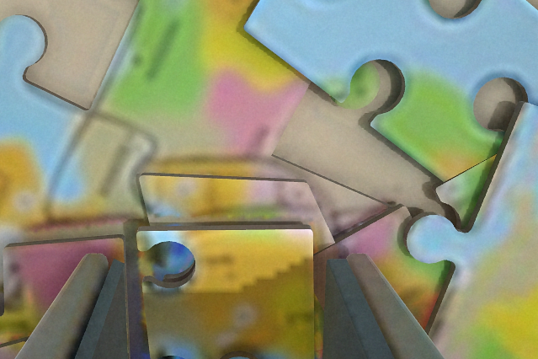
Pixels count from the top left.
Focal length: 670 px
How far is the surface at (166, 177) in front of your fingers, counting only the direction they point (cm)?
0.7 cm
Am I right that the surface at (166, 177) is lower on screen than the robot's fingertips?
no
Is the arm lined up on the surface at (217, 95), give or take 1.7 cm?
no
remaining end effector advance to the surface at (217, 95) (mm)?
9 mm
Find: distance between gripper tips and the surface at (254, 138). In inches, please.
1.2 in
